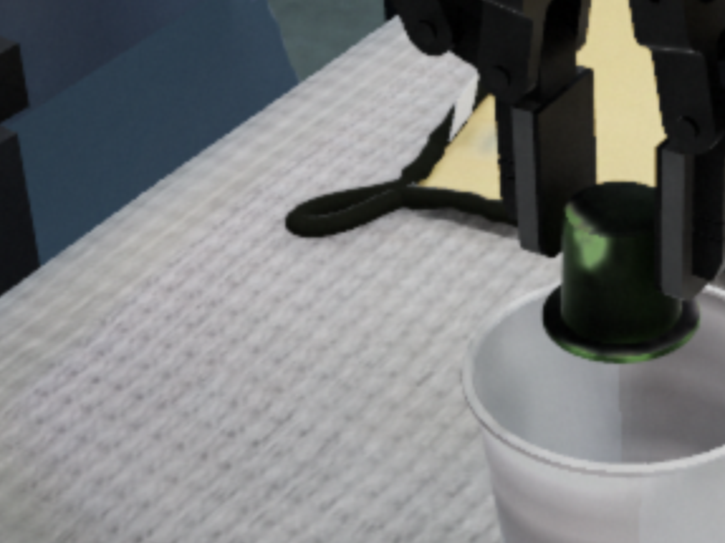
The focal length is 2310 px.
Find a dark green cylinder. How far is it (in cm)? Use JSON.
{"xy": [607, 243], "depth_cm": 47.6}
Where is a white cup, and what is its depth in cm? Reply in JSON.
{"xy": [574, 496], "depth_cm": 48.7}
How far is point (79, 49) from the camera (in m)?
0.928
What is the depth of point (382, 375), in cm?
65.0
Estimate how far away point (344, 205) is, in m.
0.719
